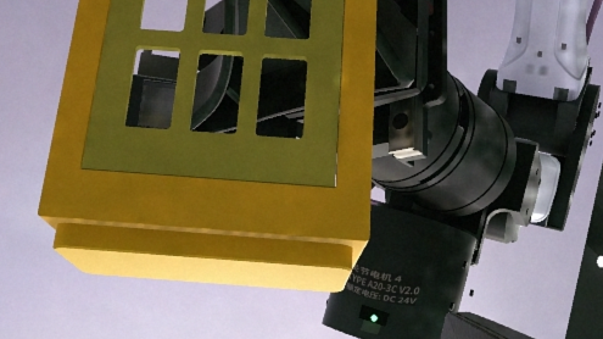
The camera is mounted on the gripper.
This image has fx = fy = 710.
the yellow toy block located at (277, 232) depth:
5 inches.
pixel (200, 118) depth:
10 inches.
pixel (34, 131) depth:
33 inches.
